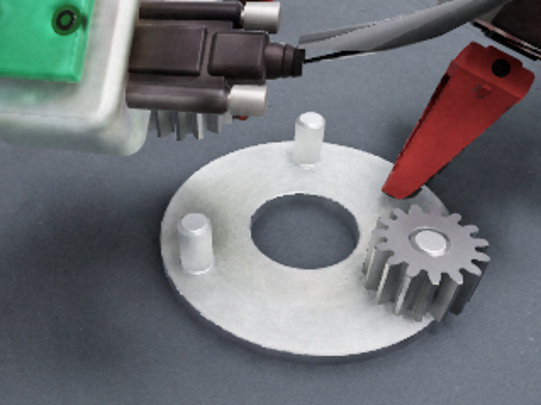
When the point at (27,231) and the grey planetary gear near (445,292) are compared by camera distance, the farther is the point at (27,231).
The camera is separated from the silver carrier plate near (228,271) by 236 millimetres.
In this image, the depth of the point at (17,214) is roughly 268 millimetres.
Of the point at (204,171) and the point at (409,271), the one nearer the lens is the point at (409,271).
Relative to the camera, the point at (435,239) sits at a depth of 222 millimetres.
